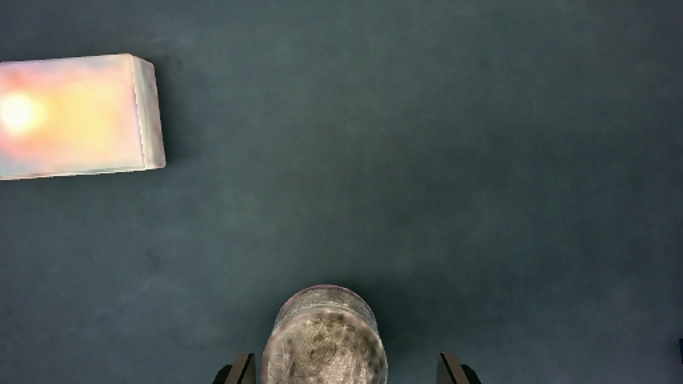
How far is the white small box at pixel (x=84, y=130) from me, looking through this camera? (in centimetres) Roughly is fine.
18 centimeters
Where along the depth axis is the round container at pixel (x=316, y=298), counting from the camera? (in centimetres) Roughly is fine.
20 centimeters
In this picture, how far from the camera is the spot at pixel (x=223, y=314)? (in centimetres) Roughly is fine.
21 centimeters
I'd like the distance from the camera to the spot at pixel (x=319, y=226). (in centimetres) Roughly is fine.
21 centimeters
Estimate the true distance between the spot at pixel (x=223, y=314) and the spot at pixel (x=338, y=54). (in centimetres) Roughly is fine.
15 centimeters
